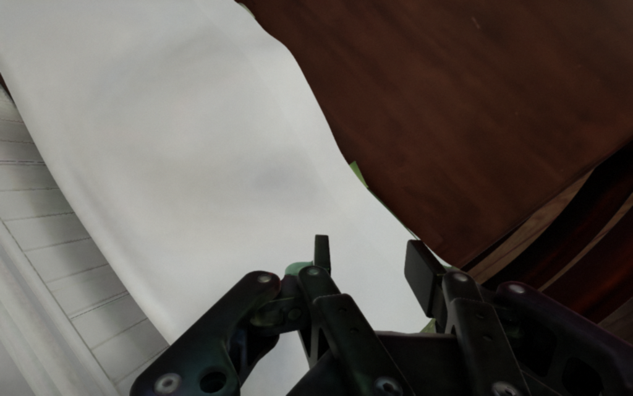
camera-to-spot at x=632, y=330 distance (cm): 93.6
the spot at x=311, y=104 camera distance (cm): 30.9
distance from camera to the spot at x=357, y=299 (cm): 28.5
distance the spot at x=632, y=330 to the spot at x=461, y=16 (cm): 116.3
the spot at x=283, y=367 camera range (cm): 24.7
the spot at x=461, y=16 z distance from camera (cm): 33.1
